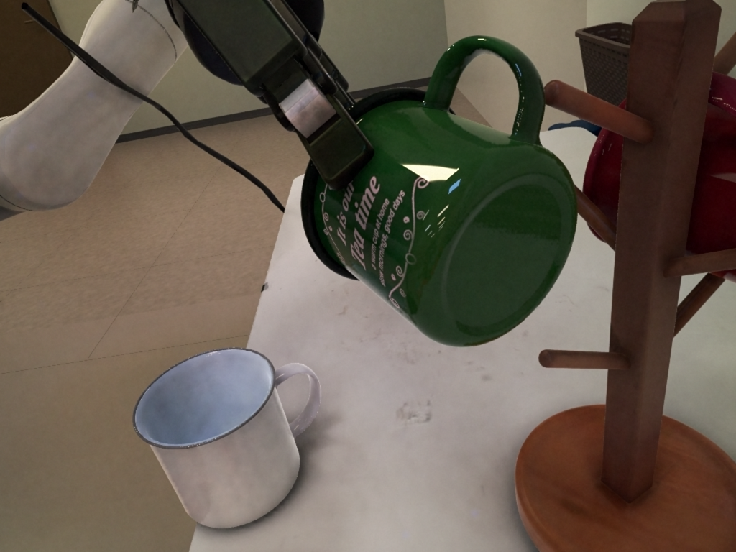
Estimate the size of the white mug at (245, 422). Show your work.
Real size ≈ 13.6 cm
Opposite edges: (166, 473), (317, 377)
Size in pixels = √((317 − 166)² + (473 − 377)²) = 179 px
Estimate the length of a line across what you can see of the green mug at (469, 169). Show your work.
Real size ≈ 9.4 cm
Opposite edges: (377, 296), (539, 75)
Size in pixels = √((539 − 377)² + (296 − 75)²) = 274 px
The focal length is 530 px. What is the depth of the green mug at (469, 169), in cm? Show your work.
Distance = focal length × real size / size in pixels = 530 × 9.4 / 274 = 18.2 cm
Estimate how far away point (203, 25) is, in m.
0.199
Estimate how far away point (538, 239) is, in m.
0.194
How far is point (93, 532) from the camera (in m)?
1.073
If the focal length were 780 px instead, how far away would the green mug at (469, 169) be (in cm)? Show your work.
Distance = focal length × real size / size in pixels = 780 × 9.4 / 274 = 26.8 cm
